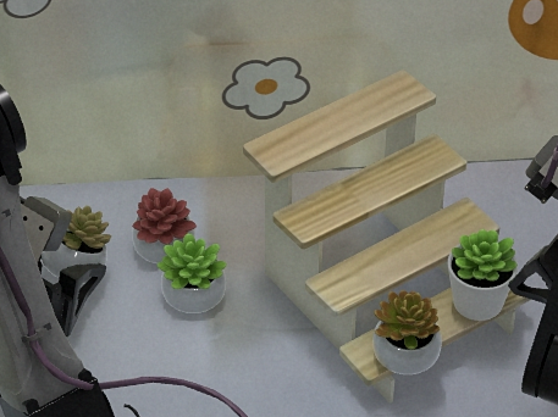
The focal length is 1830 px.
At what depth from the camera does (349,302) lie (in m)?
1.71

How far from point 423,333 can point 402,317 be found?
0.080ft

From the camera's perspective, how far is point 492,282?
1719 millimetres

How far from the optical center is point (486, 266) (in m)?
1.71

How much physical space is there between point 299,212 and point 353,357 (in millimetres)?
146

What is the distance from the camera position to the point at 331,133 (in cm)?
173.6

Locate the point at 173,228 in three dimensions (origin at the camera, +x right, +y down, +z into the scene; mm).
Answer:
(-105, 20, 1844)

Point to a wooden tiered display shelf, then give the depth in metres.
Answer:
(296, 262), 1.783 metres

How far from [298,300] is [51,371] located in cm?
40.0

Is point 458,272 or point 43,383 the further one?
point 458,272

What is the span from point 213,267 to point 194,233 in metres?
0.07

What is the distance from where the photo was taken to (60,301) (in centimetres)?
173.9

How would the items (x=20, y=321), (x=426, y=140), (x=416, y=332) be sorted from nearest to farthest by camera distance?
(x=20, y=321) → (x=416, y=332) → (x=426, y=140)

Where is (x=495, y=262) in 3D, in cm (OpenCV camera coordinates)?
(20.3, 5.1, 171.4)

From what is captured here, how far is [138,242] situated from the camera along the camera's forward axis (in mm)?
1849

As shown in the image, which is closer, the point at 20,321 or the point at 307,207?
the point at 20,321

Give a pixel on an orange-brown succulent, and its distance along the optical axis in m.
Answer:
(413, 334), 1.666 m

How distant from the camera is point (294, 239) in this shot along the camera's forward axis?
5.619ft

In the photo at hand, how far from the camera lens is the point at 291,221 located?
1722 mm

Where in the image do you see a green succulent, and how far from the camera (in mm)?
(486, 263), 1714 mm
